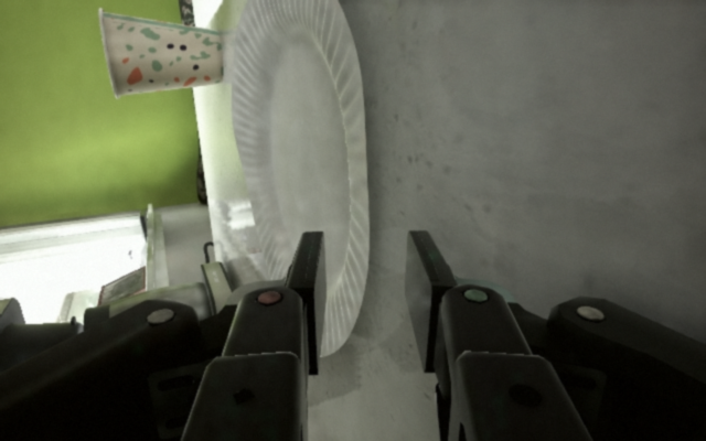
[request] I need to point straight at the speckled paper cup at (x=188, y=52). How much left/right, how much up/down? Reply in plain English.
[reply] Shift it 0.178 meters to the left and 0.084 meters up.
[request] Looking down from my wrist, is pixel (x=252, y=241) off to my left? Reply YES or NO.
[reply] YES
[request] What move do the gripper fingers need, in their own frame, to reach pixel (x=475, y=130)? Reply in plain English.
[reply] It needs 0.031 meters to the right, 0.038 meters up and 0.005 meters forward.
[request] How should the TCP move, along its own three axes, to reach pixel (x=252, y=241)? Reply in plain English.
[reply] Measured from the fingertips in the tool frame, pixel (x=252, y=241) lies 0.117 meters to the left, 0.116 meters down and 0.309 meters forward.
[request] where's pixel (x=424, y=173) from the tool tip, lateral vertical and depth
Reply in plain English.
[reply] Pixel (x=424, y=173) is 0.021 meters to the right, 0.021 meters up and 0.026 meters forward.
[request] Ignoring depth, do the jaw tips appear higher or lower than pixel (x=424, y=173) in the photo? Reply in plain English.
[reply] In the photo, the jaw tips appear lower than pixel (x=424, y=173).
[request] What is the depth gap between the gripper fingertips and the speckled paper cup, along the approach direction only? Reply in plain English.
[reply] 0.349 meters from the fingertips.
